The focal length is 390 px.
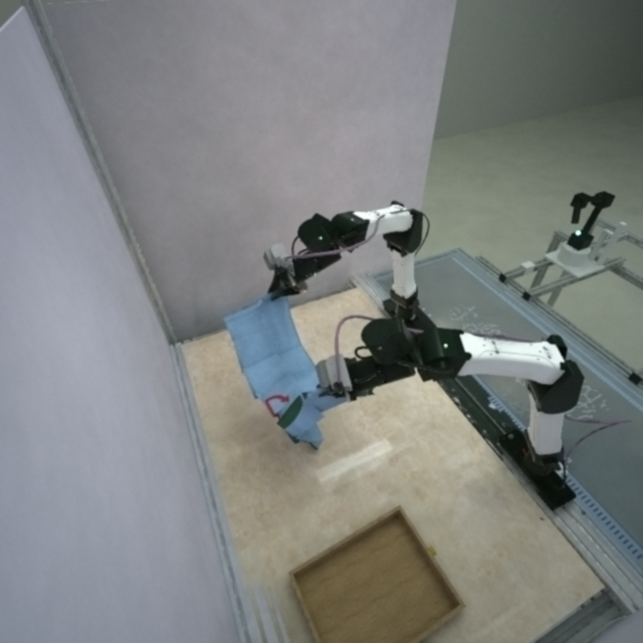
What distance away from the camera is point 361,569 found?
0.862 metres

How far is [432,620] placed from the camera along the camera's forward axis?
2.608ft

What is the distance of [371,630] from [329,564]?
14.4cm

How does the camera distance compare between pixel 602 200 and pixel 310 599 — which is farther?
pixel 602 200

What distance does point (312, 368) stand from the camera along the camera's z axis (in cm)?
100.5

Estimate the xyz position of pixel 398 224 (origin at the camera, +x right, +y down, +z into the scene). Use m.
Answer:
(0.199, -0.251, 1.004)

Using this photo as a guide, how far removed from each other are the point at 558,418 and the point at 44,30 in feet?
4.210

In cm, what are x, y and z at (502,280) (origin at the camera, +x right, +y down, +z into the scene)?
(72.9, -16.4, 155.8)

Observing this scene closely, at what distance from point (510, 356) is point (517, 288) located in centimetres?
100.4

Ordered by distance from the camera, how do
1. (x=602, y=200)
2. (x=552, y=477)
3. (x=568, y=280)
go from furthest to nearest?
1. (x=568, y=280)
2. (x=602, y=200)
3. (x=552, y=477)

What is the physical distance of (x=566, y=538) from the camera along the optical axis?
2.992ft

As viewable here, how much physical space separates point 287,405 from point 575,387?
573 mm

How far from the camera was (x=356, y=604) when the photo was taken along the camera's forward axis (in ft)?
2.680

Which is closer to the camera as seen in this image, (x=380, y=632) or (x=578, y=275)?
(x=380, y=632)

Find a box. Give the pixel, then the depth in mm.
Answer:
[394, 586], 838 mm

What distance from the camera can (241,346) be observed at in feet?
3.218

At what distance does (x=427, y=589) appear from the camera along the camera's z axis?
0.833 metres

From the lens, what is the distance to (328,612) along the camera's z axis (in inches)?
31.82
